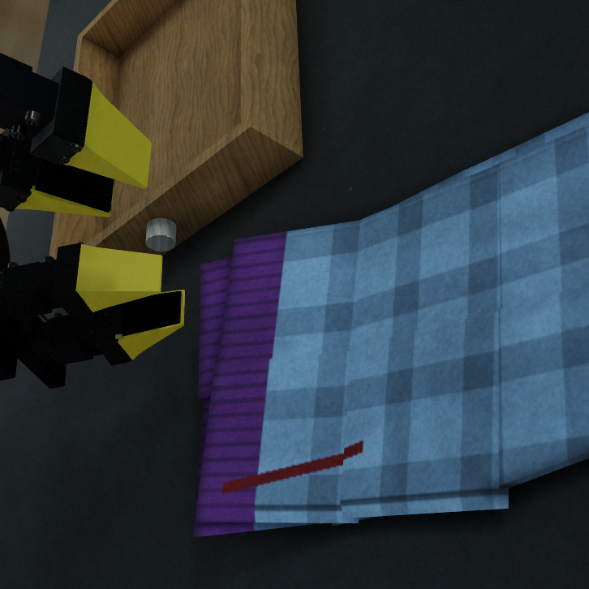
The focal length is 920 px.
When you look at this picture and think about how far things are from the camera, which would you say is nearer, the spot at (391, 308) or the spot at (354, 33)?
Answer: spot at (391, 308)
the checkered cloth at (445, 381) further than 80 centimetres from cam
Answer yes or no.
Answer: no
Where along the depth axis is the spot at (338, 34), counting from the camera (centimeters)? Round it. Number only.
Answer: 53
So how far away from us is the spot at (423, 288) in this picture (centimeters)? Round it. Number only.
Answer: 40
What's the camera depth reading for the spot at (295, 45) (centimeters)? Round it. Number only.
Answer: 56
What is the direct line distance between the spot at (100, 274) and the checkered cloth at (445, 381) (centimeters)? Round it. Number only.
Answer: 17
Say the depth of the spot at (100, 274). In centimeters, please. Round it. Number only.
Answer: 44
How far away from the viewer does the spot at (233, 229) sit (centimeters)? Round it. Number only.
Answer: 54
